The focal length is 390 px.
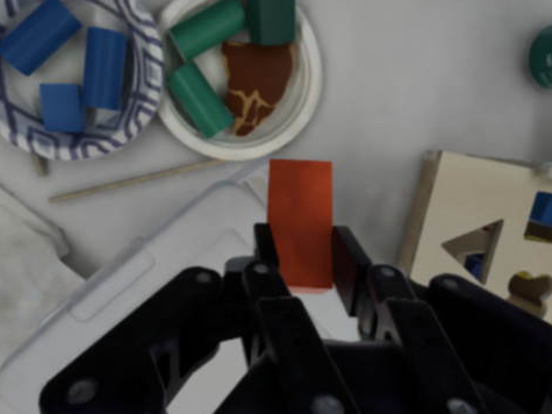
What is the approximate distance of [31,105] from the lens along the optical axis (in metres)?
0.31

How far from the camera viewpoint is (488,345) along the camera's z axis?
12.2 centimetres

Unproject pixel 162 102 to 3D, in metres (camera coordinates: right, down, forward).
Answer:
(-0.096, -0.087, 0.318)

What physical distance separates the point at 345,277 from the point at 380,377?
0.205 feet

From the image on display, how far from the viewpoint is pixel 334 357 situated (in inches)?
3.68

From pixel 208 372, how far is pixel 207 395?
1.8 cm

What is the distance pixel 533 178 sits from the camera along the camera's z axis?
0.28 metres

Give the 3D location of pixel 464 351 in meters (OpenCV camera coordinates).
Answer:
(0.060, 0.046, 0.130)

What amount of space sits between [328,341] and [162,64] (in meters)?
0.27

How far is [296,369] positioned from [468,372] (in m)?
0.07

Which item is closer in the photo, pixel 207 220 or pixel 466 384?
pixel 466 384

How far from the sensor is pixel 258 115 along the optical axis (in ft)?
1.12

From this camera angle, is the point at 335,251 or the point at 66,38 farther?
the point at 66,38

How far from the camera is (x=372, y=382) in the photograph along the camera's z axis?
87 millimetres

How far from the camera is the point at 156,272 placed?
23.7 cm

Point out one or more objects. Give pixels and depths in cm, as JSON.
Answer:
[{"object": "small blue block", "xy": [65, 113], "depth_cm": 30.3}, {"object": "blue cylinder", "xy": [21, 47], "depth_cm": 27.6}, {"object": "green cylinder", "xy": [202, 23], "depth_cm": 30.1}, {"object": "wooden skewer", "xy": [181, 169], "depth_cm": 34.6}, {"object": "brown toy", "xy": [255, 97], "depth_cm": 33.7}]

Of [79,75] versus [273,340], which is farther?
[79,75]

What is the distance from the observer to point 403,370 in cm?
9.0
